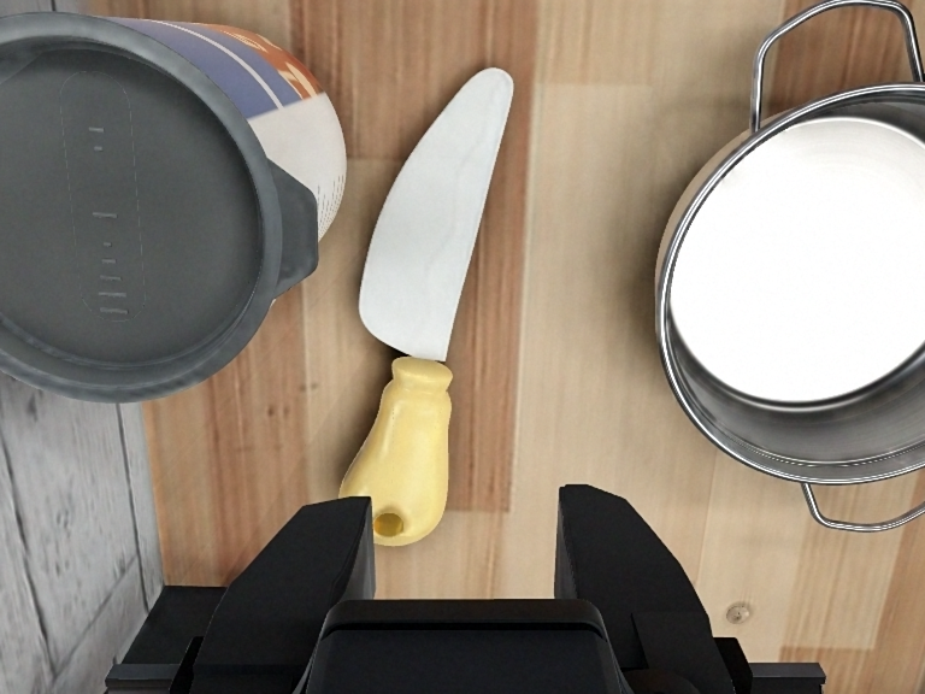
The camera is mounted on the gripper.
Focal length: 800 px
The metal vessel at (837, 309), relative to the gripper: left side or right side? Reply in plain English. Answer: My answer: right.
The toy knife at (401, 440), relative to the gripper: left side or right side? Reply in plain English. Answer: My answer: left.
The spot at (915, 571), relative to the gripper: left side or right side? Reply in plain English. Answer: My answer: right.
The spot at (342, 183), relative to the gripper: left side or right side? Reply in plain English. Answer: My answer: left.
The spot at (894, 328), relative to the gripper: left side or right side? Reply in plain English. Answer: My answer: right.
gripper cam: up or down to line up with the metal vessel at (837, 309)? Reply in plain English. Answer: The answer is up.
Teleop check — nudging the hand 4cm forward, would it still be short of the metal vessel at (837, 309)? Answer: yes
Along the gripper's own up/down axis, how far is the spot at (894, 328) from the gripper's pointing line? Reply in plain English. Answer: Estimate: 1.5cm up.
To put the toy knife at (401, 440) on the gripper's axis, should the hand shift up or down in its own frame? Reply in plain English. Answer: It's down.
